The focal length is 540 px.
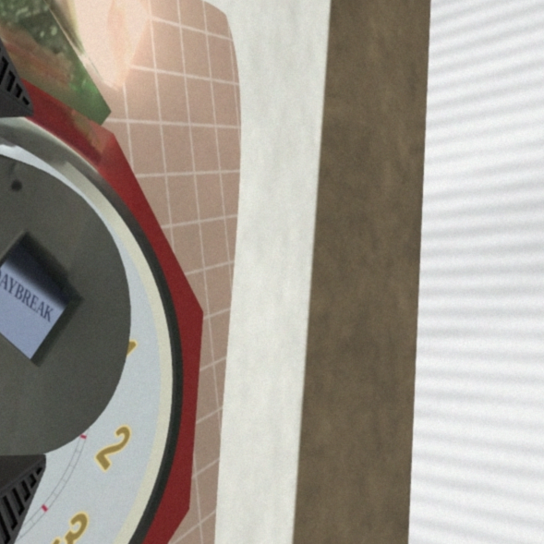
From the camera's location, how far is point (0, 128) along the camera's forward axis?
0.353m

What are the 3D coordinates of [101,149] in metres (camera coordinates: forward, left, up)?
(0.413, 0.133, 0.095)

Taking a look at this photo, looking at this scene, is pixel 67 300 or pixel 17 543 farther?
pixel 67 300

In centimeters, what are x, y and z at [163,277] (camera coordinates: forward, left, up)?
(45.2, 9.2, -0.5)

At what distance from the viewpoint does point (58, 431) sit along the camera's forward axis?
0.341 meters

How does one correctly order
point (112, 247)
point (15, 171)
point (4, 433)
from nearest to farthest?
point (4, 433) → point (15, 171) → point (112, 247)

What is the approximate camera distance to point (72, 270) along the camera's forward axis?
1.206 feet

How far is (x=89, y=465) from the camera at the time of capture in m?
0.382

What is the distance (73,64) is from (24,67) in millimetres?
44

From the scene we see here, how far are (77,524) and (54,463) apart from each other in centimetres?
4.8

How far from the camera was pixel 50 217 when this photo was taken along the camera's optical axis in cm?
35.8

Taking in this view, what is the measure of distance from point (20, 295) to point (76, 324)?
1.60 inches

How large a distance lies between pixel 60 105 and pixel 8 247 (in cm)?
12.0

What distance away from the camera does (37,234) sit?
0.351 meters

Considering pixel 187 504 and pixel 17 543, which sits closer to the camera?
pixel 17 543

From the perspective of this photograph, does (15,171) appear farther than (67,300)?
No

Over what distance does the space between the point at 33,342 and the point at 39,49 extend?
0.717 ft

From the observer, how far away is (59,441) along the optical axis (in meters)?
0.340

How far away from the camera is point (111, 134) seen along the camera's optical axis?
16.79 inches

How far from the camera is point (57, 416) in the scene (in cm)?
34.3

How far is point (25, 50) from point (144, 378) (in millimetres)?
264

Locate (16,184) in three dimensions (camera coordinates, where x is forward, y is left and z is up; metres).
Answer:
(0.341, 0.164, 0.056)

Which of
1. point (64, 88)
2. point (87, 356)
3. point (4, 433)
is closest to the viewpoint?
point (4, 433)
